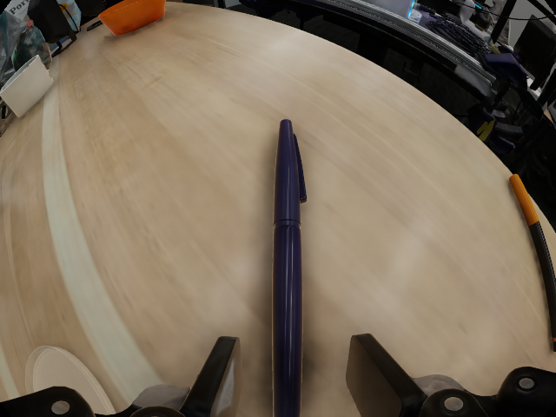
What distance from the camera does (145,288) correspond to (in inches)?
3.51

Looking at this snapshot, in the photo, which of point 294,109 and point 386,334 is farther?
point 294,109

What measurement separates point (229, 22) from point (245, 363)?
0.324 m

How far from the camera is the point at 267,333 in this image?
8.3 cm

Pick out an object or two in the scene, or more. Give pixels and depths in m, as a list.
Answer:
- dark marker (289, 305): 0.078 m
- white cup (40, 92): 0.170 m
- orange bowl (135, 14): 0.207 m

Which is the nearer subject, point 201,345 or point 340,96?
point 201,345

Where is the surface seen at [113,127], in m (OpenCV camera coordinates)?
(-0.122, -0.060, 0.135)

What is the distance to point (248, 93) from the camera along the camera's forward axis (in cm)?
14.5

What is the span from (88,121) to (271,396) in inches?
8.96

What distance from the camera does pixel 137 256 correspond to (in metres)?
0.096

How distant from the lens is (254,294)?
90mm

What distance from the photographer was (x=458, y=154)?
5.02 inches

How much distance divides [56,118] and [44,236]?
0.473ft

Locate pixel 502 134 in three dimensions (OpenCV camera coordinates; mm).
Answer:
(448, -148, 294)

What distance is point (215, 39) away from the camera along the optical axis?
192 mm

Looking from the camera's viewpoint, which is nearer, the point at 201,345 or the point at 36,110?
the point at 201,345

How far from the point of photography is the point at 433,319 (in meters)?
0.083

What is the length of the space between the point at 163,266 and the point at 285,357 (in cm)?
6.5
